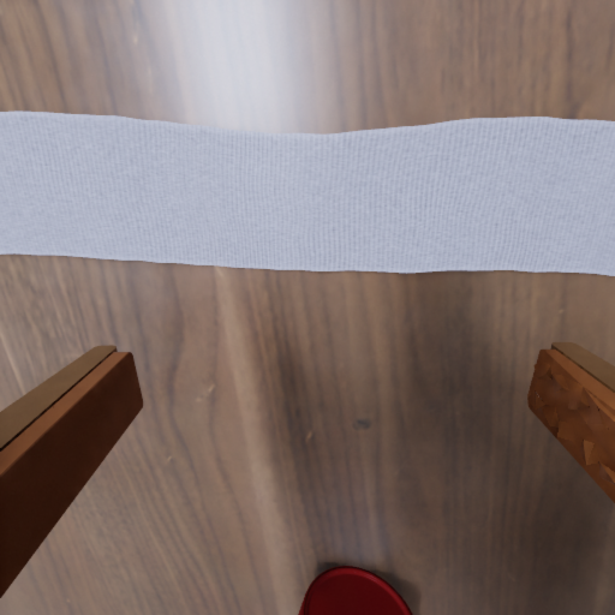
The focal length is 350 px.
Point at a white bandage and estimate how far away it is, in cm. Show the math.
Location: (514, 190)
Edge pixels: (306, 270), (308, 133)
Apparent span = sqrt((308 - 306)^2 + (270 - 133)^2) = 137 px
True span ≈ 5.0 cm
Depth = focal length * true span / apparent span = 350 * 5.0 / 137 = 12.8 cm
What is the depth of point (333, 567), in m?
0.190
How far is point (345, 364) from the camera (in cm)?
15.8
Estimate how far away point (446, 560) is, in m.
0.189
